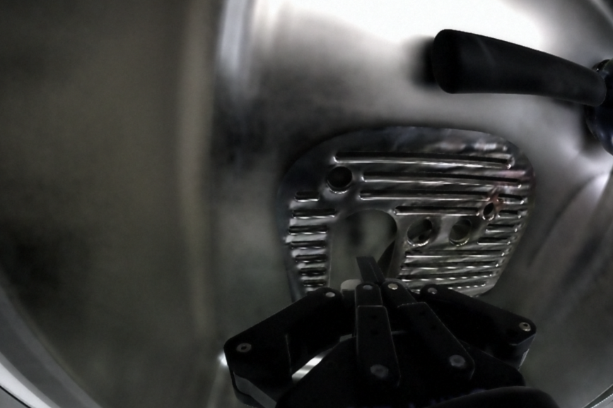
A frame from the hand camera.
How far left or right should I steer the arm to line up with pixel (265, 280)? [cm] Roughly is fine. Write numbers in words. six centimetres left
how much distance between gripper fingers and pixel (379, 247)
[cm] Roughly is fine. Write numbers in words. two centimetres
how far should the hand go to the side and up or down to be in front of pixel (499, 296)
[cm] Roughly is fine. Write numbers in words. fourteen centimetres right, four centimetres down
